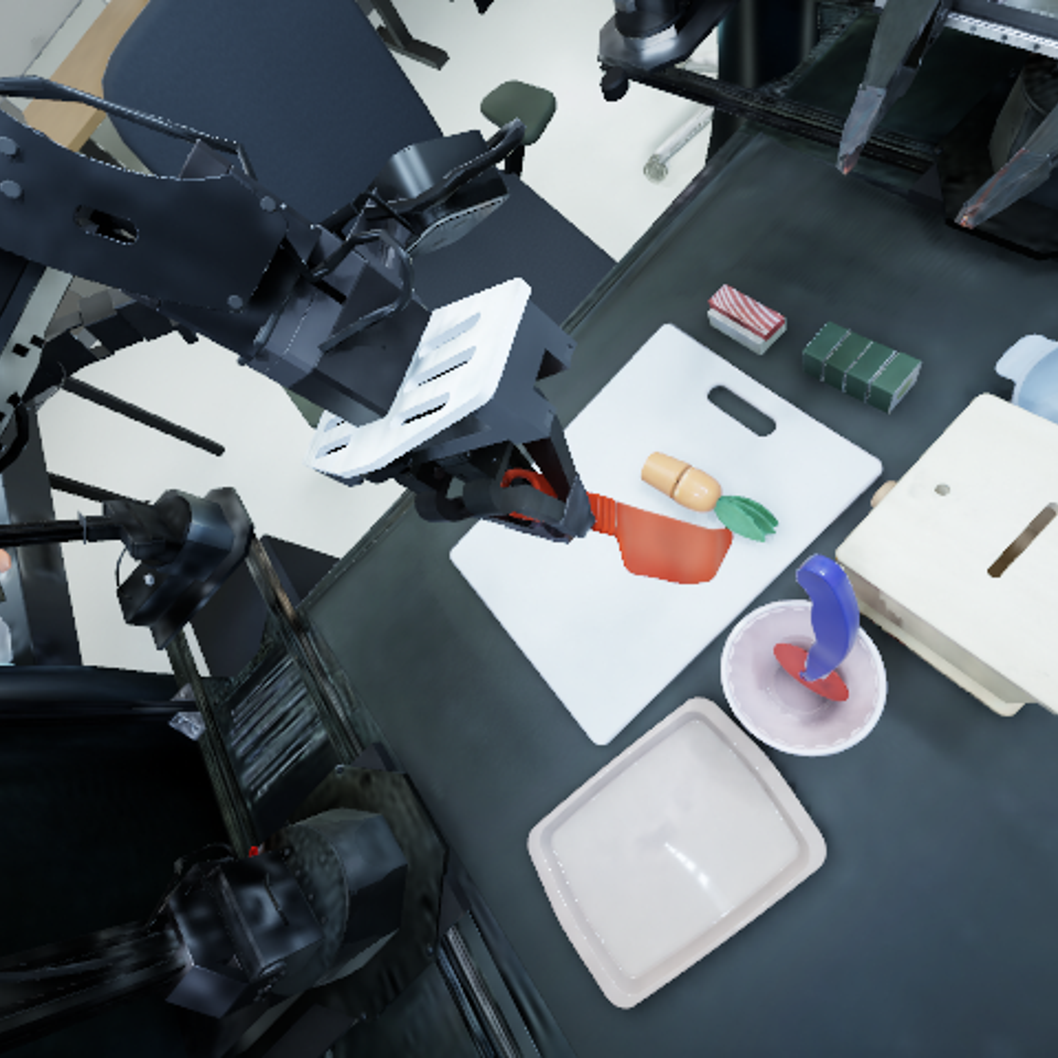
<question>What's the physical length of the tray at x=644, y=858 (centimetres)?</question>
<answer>23 cm</answer>
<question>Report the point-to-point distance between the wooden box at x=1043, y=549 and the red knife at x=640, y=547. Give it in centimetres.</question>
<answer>25 cm</answer>
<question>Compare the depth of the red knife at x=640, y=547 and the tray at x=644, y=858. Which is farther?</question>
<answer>the tray</answer>
